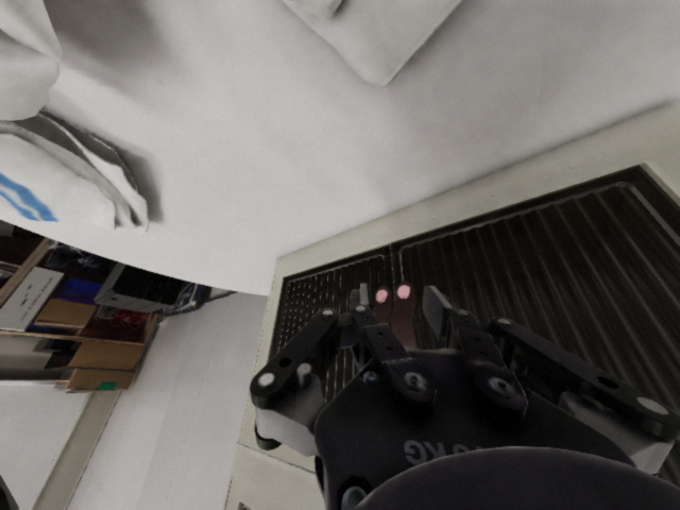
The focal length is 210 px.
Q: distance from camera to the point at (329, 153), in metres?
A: 0.208 m.
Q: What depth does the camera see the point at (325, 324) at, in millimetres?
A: 106 mm.
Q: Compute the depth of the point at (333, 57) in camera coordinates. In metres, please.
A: 0.146 m.
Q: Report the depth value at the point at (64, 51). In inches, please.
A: 5.9 in.
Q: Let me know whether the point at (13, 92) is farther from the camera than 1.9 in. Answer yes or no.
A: Yes.
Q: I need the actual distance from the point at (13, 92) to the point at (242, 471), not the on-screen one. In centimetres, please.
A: 36.0 cm.
